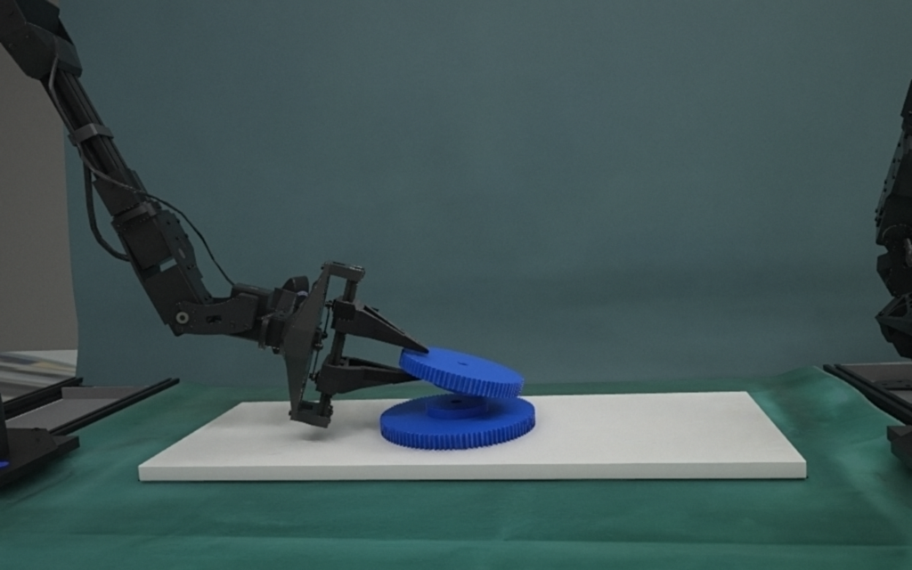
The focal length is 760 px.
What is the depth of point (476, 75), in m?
0.965
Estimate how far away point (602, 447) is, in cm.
64.7
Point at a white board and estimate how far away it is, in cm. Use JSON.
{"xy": [354, 439], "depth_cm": 71.4}
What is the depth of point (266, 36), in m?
1.026
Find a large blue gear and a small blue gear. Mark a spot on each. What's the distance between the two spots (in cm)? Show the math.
Large blue gear: at (435, 430), depth ≈ 67.7 cm
Small blue gear: at (433, 368), depth ≈ 67.7 cm
Offset in the image plane ≈ 5.6 cm
Depth offset = 67.7 - 67.7 = 0.0 cm
Straight-line distance = √(offset in the image plane² + depth offset²) = √(5.6² + 0.0²) = 5.6 cm
